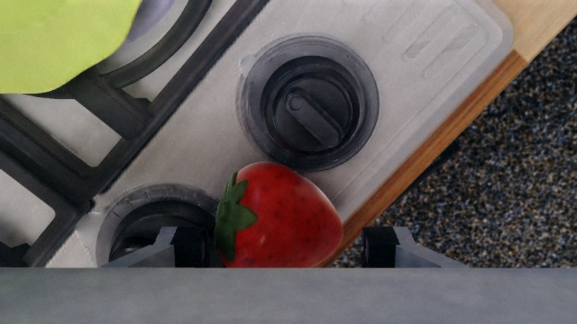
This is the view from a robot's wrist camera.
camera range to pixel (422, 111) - 221 mm.
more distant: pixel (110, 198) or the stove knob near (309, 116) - Pixel (110, 198).
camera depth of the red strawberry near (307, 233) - 200 mm.
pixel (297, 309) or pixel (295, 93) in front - Pixel (297, 309).
